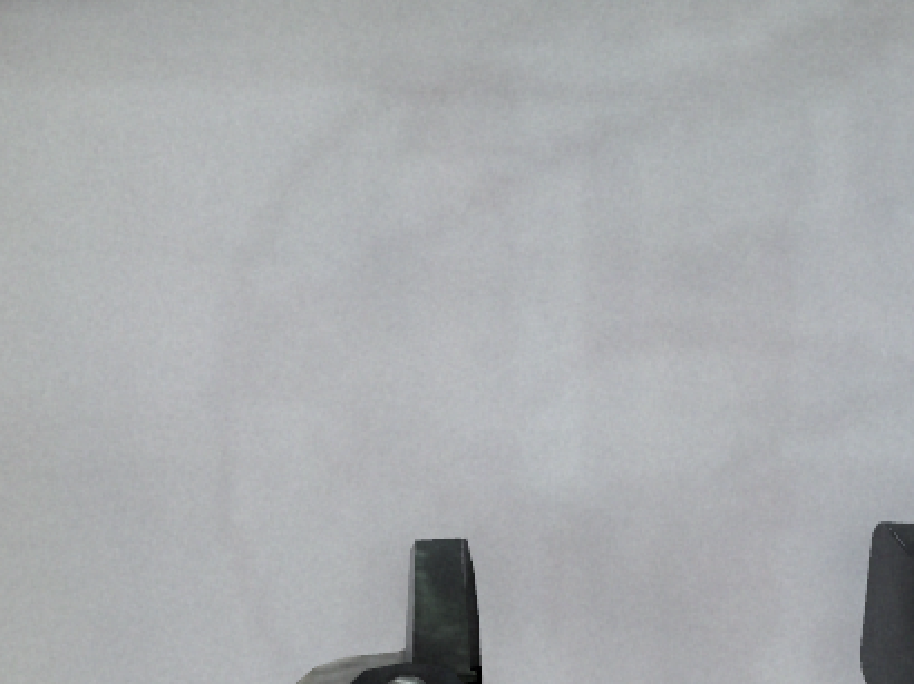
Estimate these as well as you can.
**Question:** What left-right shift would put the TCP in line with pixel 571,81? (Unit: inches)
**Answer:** left: 0.2 in

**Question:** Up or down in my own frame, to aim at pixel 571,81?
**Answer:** up

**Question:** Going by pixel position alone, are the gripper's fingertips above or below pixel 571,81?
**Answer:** below

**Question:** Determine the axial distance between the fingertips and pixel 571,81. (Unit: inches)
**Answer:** 2.5 in

